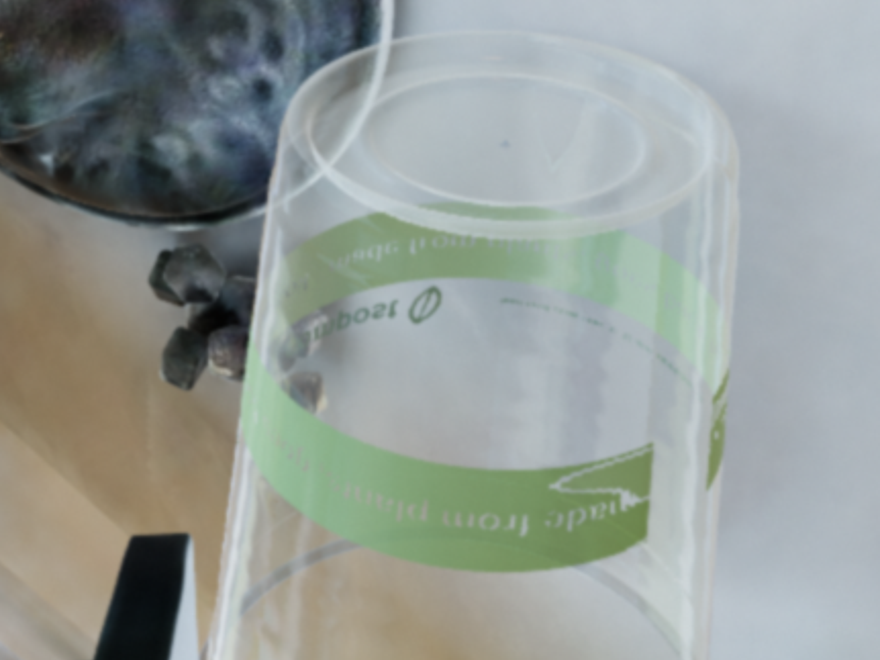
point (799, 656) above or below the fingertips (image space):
below
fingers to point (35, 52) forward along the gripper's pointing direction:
2.8 centimetres
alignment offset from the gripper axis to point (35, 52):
6.3 centimetres to the left, then 6.0 centimetres up
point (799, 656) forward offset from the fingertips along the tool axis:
6.7 centimetres
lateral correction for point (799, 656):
6.4 centimetres to the right
